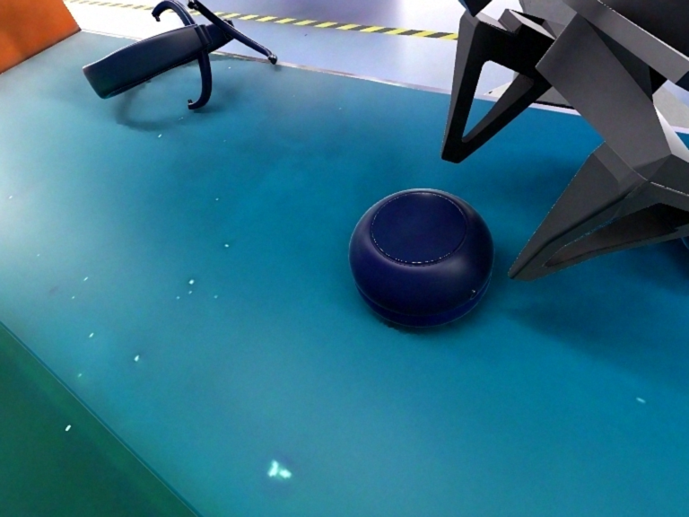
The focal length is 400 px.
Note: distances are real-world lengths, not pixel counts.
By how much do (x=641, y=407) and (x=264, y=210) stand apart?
0.253 metres

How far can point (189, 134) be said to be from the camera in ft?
1.259

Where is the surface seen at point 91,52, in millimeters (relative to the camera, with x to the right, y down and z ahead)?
(-352, -286, 554)

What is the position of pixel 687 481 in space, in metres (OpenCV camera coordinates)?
(0.140, 0.091, 0.162)

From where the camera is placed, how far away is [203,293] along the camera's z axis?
0.265m

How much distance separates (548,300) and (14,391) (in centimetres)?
32.9

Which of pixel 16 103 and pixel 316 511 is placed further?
pixel 16 103

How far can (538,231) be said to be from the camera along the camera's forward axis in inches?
6.51

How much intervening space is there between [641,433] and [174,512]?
8.66 inches

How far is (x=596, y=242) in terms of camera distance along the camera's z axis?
0.173m

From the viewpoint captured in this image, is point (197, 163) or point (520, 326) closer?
point (520, 326)

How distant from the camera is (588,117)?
0.447 feet

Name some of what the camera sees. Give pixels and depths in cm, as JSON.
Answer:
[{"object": "dark navy ear cup", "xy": [393, 250], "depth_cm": 20.2}]

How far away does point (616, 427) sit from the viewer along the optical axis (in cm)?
17.7

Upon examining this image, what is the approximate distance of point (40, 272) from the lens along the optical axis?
0.306 m

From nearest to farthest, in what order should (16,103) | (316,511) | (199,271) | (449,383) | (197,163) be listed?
(316,511) → (449,383) → (199,271) → (197,163) → (16,103)

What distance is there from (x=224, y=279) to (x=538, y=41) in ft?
0.747

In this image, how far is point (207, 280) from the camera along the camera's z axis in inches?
10.67
